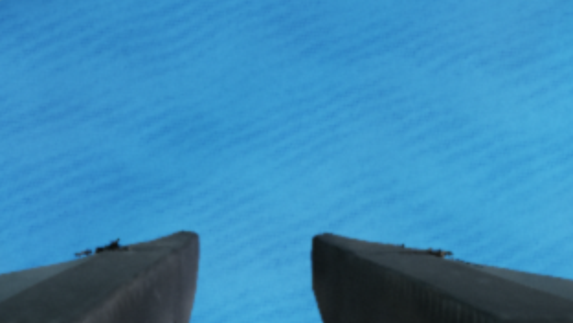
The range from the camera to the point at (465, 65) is 25.8 cm.
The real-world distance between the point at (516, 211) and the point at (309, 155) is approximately 7.4 cm.
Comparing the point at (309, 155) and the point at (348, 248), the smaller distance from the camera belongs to the point at (348, 248).
